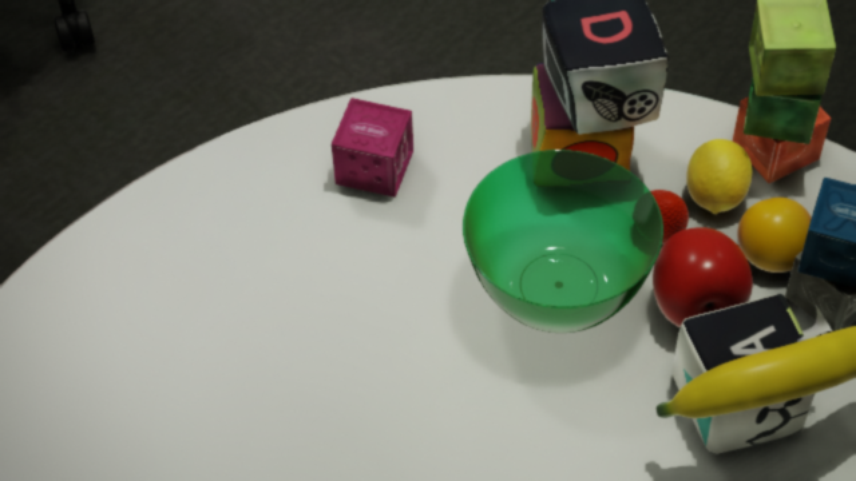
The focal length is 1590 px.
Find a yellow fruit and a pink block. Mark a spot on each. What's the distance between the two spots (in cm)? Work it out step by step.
Yellow fruit: at (730, 174), depth ≈ 127.6 cm
Pink block: at (365, 142), depth ≈ 130.2 cm
Offset across the image ≈ 29.5 cm
Depth offset = 130.2 - 127.6 = 2.6 cm
Total distance = √(offset across the image² + depth offset²) = √(29.5² + 2.6²) = 29.6 cm
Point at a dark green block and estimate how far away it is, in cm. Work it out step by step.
Position in the image: (799, 124)
Opposite edges: (747, 106), (817, 117)
Span in pixels = √((817 - 747)² + (117 - 106)²) = 71 px
Real span ≈ 5.5 cm
Distance = focal length · real span / span in pixels = 1590 · 5.5 / 71 = 123.2 cm
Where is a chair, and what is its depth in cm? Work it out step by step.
Position in the image: (68, 35)
Opposite edges: (55, 28), (89, 18)
Span in pixels = √((89 - 55)² + (28 - 18)²) = 35 px
Real span ≈ 5.2 cm
Distance = focal length · real span / span in pixels = 1590 · 5.2 / 35 = 236.2 cm
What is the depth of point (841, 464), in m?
1.174
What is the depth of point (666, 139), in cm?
136.3
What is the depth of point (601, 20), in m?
1.229
